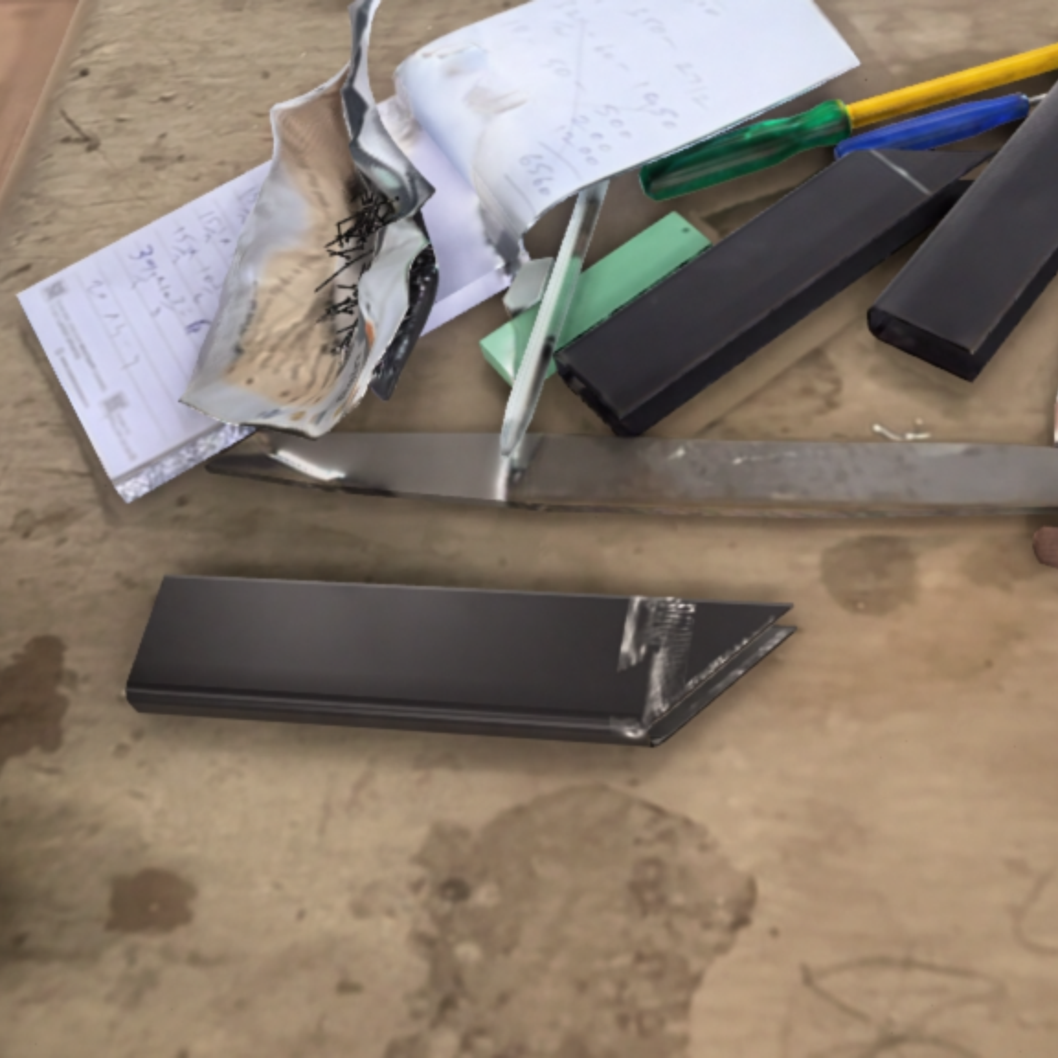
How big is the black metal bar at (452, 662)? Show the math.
Physical span ≈ 18.1 cm
Edges: (139, 648), (741, 676)
Span in pixels = √((741 - 139)² + (676 - 648)²) = 603 px
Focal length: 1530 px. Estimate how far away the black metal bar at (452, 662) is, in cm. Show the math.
Depth = focal length × physical span / span in pixels = 1530 × 18.1 / 603 = 45.9 cm
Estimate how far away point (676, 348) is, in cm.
49.4
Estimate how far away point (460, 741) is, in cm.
44.7
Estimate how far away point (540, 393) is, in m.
0.51
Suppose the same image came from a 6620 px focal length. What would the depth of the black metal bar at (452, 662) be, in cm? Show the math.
Depth = focal length × physical span / span in pixels = 6620 × 18.1 / 603 = 198.7 cm
